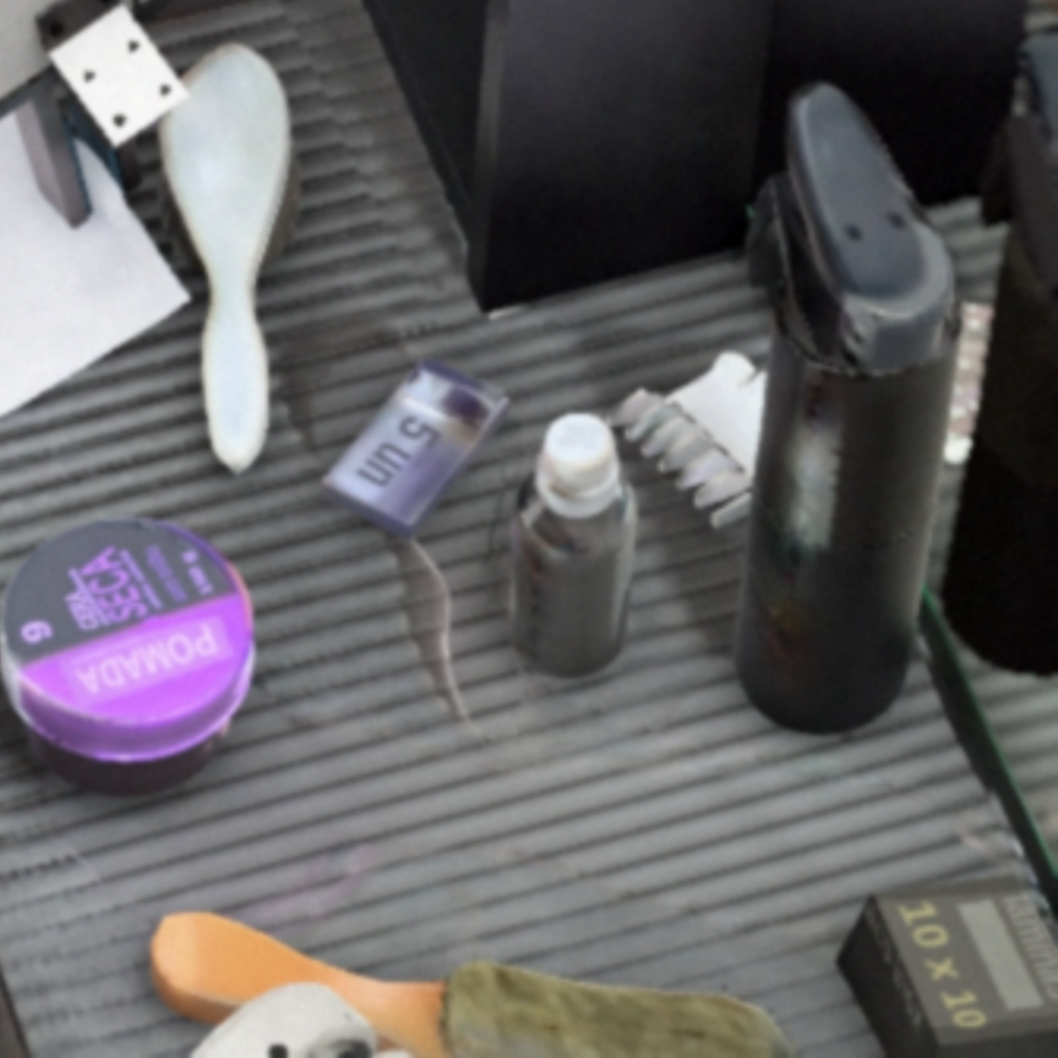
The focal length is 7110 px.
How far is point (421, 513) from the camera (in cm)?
212.3
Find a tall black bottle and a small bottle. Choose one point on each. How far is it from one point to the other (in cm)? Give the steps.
Tall black bottle: pixel (832, 636), depth: about 203.8 cm
Small bottle: pixel (547, 585), depth: about 206.0 cm
Offset across the image: about 8.1 cm
Depth offset = 206.0 - 203.8 = 2.2 cm
Distance = sqrt(offset across the image^2 + depth offset^2) = sqrt(8.1^2 + 2.2^2) = 8.4 cm
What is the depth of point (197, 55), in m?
2.24
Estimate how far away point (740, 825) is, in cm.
206.6
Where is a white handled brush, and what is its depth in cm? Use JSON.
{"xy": [219, 143], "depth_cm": 218.3}
